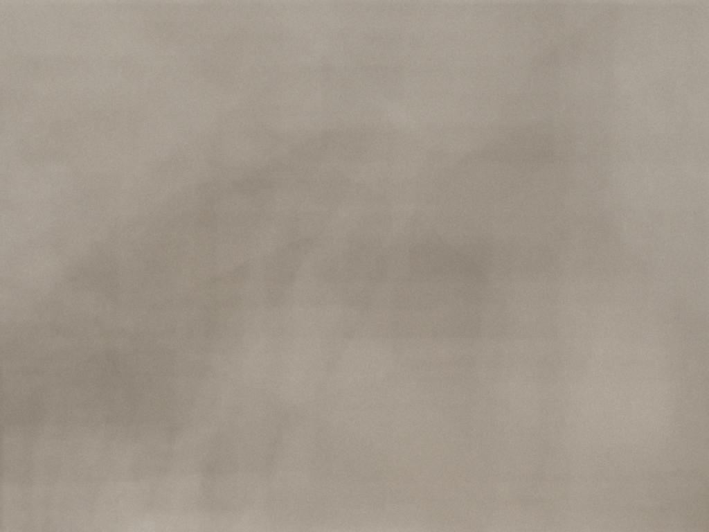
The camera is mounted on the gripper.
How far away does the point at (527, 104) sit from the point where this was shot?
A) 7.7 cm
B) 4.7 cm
A) 7.7 cm
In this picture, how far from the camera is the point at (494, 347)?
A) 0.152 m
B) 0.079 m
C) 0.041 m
B) 0.079 m
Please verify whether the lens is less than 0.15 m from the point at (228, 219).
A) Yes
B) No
A) Yes
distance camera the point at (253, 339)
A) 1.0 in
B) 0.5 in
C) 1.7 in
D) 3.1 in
D) 3.1 in
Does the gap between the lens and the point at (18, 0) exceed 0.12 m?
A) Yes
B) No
B) No
